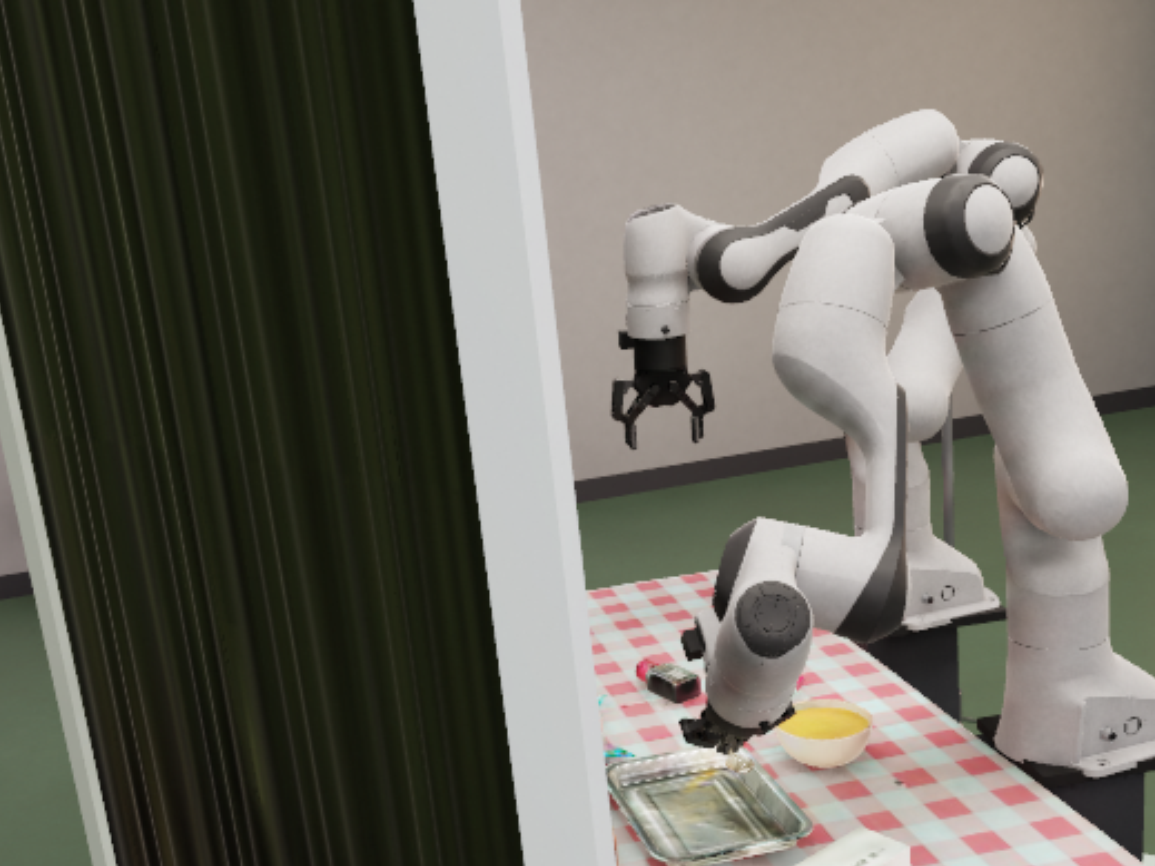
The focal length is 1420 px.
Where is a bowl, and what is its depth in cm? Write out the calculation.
Location: (833, 737)
Endpoints: (776, 733), (869, 733)
Size in the image = 869 - 776 = 93 px
Actual size ~ 10.8 cm
Distance = focal length * actual size / size in the image = 1420 * 10.8 / 93 = 164.9 cm
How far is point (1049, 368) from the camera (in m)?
1.516
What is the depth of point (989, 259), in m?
1.409
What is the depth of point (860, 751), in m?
1.695
